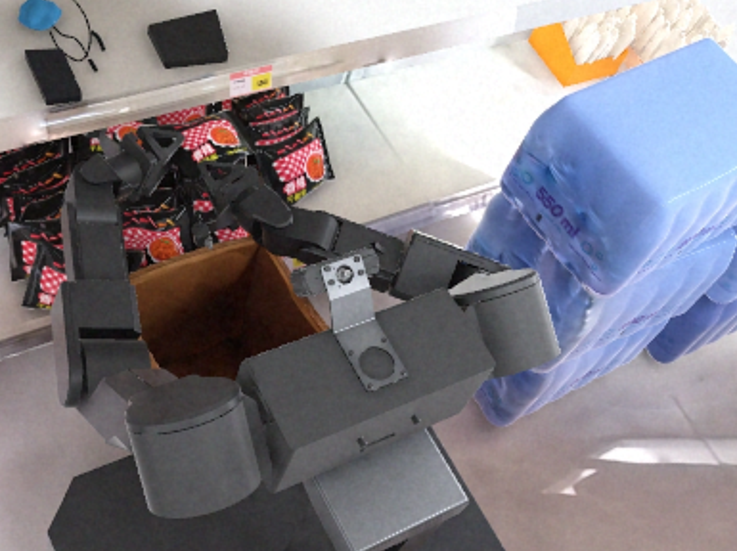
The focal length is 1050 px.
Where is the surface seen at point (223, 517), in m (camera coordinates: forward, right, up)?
(1.517, -0.211, -0.351)

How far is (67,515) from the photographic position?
1460 mm

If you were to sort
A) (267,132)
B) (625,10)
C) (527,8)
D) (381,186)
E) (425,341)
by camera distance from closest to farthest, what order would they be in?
(425,341)
(527,8)
(267,132)
(381,186)
(625,10)

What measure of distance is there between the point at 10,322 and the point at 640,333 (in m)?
1.149

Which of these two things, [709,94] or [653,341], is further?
[653,341]

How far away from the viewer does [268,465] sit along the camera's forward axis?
108.3 cm

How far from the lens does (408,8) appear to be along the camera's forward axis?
5.431 feet

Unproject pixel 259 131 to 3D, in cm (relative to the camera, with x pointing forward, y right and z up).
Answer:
(197.1, -20.6, 27.2)

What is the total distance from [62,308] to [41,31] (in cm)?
38.5

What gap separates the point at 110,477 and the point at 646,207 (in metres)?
0.860

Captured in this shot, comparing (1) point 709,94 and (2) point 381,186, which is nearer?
(1) point 709,94

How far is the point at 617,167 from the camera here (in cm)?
151.7

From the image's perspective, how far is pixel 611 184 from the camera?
152.8 centimetres

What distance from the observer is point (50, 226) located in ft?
5.675

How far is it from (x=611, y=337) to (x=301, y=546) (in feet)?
2.671

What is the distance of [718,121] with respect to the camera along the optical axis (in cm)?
161.3

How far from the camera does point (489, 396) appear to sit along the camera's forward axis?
77.95 inches
